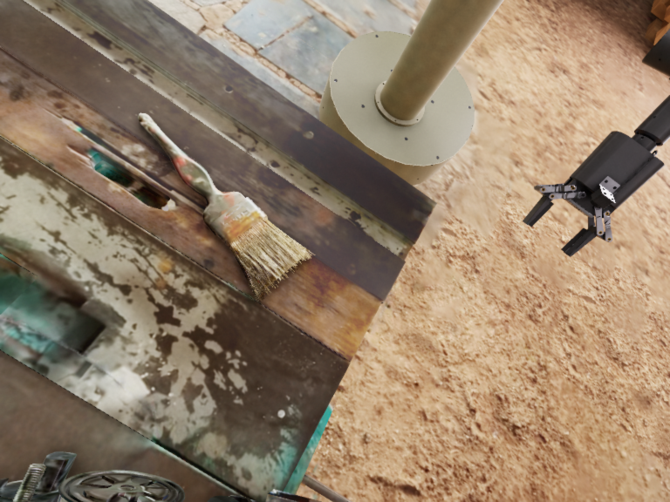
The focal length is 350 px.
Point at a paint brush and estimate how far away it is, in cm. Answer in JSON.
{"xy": [241, 213], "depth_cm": 36.2}
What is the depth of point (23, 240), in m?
0.316
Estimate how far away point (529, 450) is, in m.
1.375
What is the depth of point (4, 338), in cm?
29.2
